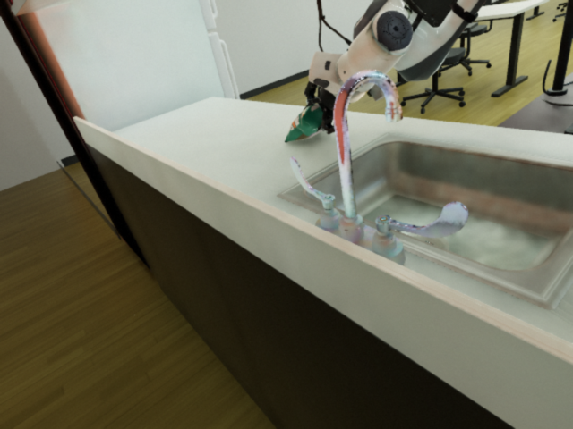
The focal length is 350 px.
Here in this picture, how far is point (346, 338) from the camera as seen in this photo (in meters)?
0.448

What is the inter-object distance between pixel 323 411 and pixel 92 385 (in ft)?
4.040

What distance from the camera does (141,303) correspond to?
1853 mm

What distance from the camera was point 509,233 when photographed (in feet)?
2.142

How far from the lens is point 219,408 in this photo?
4.164 ft

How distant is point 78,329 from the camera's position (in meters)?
1.779

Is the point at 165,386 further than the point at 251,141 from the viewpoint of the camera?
Yes

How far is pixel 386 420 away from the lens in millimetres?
474

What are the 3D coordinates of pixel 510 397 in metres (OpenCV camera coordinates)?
(0.177, 0.145, 0.277)

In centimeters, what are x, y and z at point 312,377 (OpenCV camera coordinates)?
(4.7, 29.2, 62.7)

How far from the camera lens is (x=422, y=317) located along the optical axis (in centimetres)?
31.5

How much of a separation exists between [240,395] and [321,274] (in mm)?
1081

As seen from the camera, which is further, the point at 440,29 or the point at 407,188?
the point at 407,188

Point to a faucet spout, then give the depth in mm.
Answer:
[349, 206], 480 mm

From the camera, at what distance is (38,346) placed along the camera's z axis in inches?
68.18

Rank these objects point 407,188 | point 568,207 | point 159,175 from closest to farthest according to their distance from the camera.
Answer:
point 568,207
point 159,175
point 407,188

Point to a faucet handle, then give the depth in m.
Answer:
(453, 215), 0.391 m

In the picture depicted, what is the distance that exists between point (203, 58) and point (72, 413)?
5.334 ft

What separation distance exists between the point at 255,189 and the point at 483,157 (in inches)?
18.31
